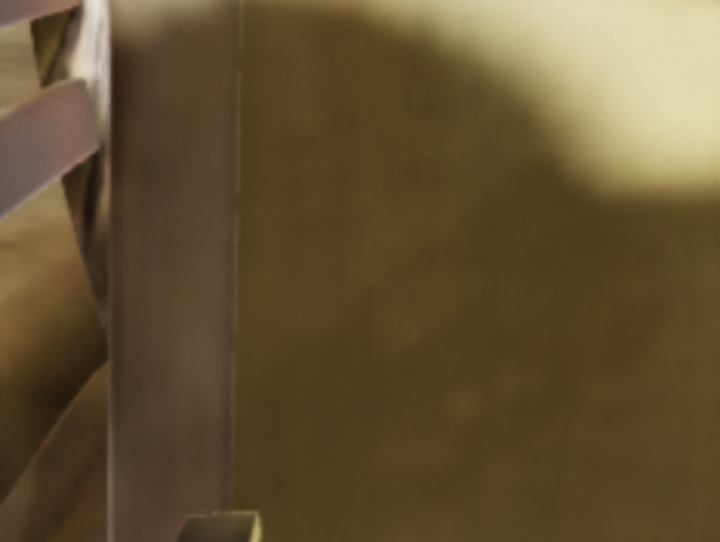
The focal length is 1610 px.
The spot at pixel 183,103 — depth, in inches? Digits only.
12.1
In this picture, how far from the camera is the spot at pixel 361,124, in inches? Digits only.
12.2
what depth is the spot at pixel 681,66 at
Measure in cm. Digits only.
31.3
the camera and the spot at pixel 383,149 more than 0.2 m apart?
yes
